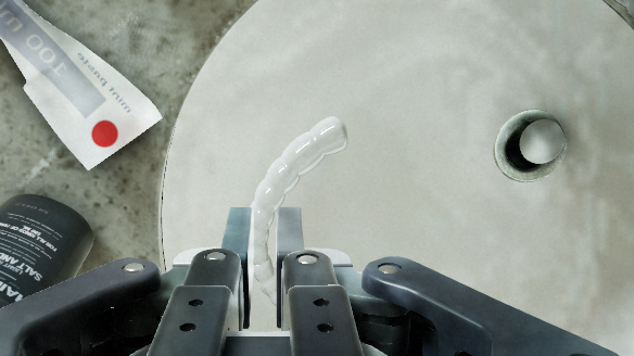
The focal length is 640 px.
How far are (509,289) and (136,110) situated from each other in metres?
0.370

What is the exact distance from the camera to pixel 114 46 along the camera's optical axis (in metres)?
0.341

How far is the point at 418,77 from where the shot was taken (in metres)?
0.506

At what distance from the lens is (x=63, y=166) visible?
1.163 feet

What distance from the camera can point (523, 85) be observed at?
1.717 ft

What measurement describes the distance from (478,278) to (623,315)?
114mm

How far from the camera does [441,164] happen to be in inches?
21.02

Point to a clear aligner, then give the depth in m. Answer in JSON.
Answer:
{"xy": [327, 139], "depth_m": 0.187}

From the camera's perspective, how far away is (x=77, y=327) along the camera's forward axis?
12.8 centimetres

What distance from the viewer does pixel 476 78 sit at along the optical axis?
0.516 meters

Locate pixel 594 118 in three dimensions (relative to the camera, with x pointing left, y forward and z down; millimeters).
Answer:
(-219, 517, -47)

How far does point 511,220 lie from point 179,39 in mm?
340

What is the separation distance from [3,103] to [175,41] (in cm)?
10.1

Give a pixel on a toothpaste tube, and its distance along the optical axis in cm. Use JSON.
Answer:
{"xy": [68, 106], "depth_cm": 33.6}

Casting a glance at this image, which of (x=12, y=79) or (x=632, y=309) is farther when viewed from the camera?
(x=632, y=309)

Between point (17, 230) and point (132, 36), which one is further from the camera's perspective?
point (132, 36)

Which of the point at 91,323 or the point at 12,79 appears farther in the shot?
the point at 12,79

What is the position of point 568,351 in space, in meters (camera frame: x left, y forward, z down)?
(-0.044, 0.116, 0.030)

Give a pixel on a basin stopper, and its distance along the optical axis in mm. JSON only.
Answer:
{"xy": [541, 138], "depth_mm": 529}

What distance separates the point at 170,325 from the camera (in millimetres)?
112
